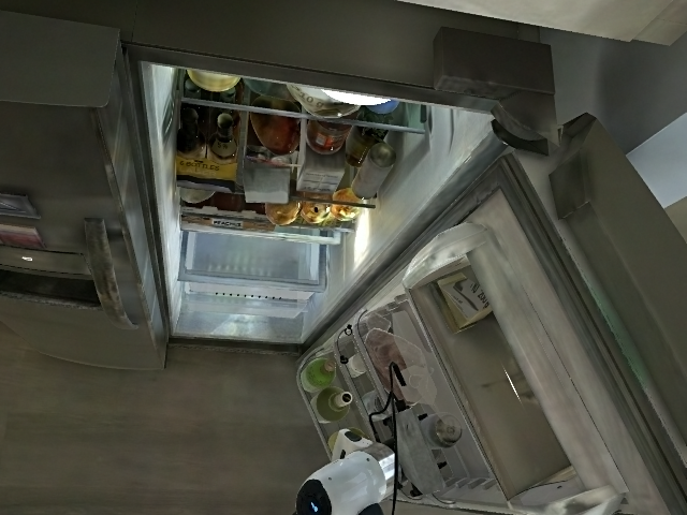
The distance from the slim can at (360, 186) to the olive-green bottle at (331, 403) is 1.8 ft.
As the crow flies, the spot at pixel (185, 384) to the spot at pixel (619, 96) is 6.0 ft.
Between the spot at pixel (253, 467) and the olive-green bottle at (331, 403), the nearer to the camera turns out to be the olive-green bottle at (331, 403).
Comparing the spot at pixel (514, 70) and the slim can at (360, 186), the smaller distance from the camera belongs to the spot at pixel (514, 70).
The spot at pixel (20, 387) is at a depth of 7.0 ft.
Taking depth into account, the spot at pixel (663, 356) and the spot at pixel (253, 467) are 5.9 ft apart.
The distance from the camera to the spot at pixel (663, 356) is 2.3 ft.
Measured from the camera, the spot at pixel (240, 436) is 7.4 ft away.
